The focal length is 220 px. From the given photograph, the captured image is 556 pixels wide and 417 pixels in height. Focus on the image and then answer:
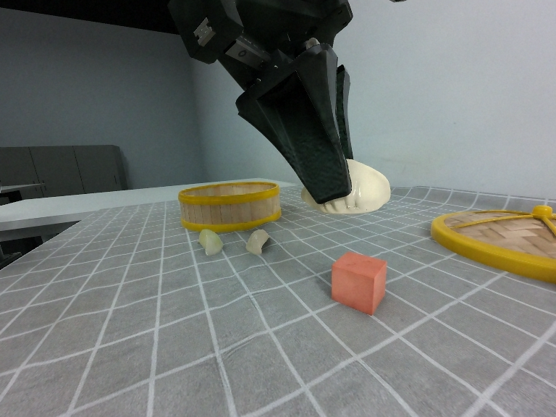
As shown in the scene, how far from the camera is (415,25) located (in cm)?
52.1

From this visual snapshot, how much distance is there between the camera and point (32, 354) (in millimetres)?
151

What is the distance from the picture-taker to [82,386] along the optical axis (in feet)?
0.422

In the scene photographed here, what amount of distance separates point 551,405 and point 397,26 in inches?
29.32

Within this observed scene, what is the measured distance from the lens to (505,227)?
0.265 m

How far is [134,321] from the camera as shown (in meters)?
0.182

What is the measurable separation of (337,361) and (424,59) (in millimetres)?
663

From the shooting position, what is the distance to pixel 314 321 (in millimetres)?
171

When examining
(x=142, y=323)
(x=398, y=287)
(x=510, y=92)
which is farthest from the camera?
(x=510, y=92)

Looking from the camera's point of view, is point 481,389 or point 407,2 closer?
point 481,389

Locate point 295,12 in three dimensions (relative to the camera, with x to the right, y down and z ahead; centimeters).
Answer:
(0.7, -8.3, 9.3)

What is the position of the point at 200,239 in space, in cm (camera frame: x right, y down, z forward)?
(-11.6, 4.7, 32.5)

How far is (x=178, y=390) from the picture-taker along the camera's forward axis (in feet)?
0.407

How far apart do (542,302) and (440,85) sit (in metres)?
0.500

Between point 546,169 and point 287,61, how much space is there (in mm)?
530

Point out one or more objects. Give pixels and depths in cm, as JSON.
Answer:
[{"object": "dumpling", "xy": [253, 245], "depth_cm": 30.0}, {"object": "yellow rimmed bamboo steamer lid", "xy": [510, 251], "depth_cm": 22.6}, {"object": "orange cube block", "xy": [352, 281], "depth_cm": 17.6}]

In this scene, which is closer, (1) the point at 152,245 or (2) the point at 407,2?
(1) the point at 152,245

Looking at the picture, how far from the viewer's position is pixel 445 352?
139mm
